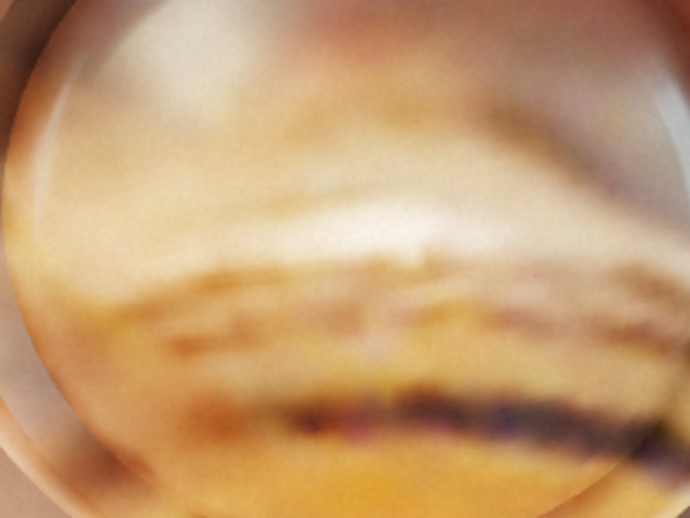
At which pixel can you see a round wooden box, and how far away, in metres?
(235, 135), 0.069 metres

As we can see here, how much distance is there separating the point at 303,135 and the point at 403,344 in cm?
1.5

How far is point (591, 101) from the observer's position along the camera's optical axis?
6.8 cm

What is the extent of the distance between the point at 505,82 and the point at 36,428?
0.133 ft

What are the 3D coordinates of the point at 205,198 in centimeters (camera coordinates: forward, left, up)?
(7.0, 0.9, 0.4)

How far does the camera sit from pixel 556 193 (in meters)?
0.07

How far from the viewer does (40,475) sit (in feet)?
0.27

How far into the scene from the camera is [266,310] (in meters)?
0.07

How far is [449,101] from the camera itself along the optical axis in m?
0.07

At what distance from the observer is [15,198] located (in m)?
0.07

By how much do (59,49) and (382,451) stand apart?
34mm

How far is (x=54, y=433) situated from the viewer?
0.265 ft

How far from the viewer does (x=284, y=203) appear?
0.07m

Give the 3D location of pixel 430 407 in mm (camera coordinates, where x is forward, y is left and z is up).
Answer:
(75, -6, -10)
